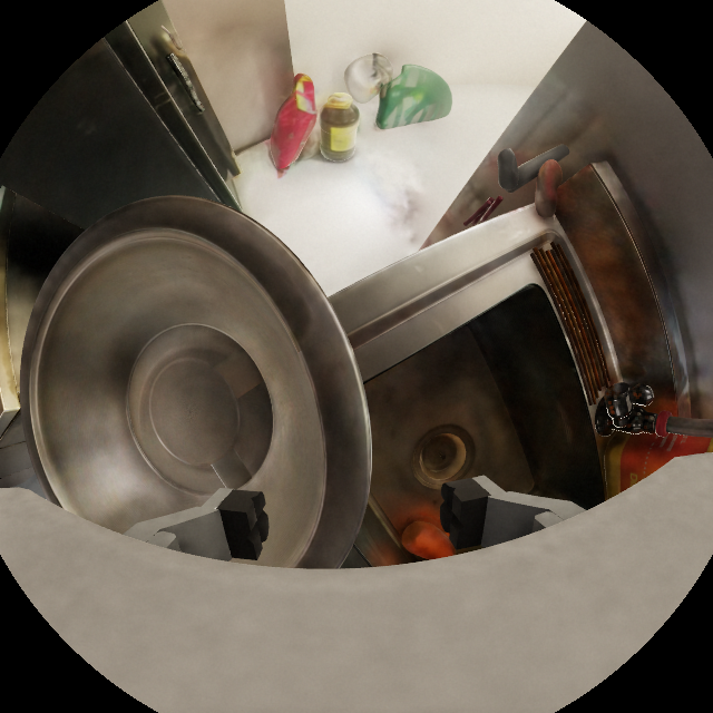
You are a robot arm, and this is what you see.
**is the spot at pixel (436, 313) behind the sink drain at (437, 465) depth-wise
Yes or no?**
no

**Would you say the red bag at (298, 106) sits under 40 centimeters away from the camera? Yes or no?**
no

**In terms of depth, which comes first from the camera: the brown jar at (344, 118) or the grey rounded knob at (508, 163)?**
grey rounded knob

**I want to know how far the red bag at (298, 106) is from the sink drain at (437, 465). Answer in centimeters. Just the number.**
118.1

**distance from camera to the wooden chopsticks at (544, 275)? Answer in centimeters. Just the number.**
24.8

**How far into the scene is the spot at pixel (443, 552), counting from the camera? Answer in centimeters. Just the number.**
37.3

